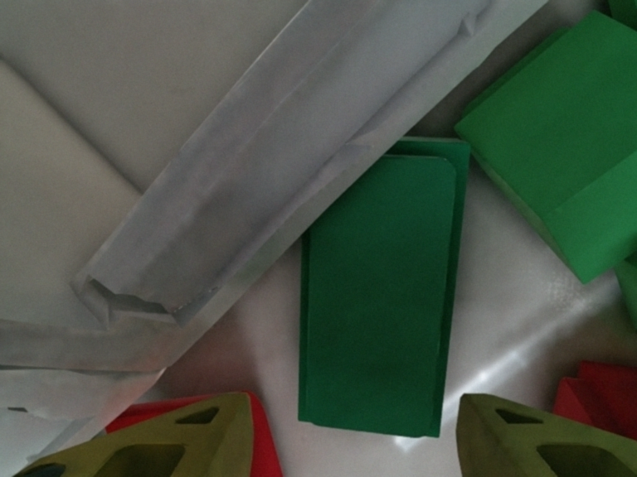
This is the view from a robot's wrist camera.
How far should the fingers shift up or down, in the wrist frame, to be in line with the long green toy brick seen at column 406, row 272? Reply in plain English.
Around 2.7 cm up, I think.

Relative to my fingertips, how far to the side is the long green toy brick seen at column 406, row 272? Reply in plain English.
1.0 cm to the right.

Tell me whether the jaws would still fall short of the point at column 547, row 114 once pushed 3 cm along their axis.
No.

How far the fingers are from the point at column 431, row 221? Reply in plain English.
4.1 cm in a straight line.

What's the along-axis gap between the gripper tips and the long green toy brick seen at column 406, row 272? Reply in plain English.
Roughly 0.8 cm ahead of the tips.

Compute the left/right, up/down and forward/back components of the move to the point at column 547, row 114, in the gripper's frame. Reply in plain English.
Go 3.3 cm to the right, 5.6 cm up and 1.4 cm forward.

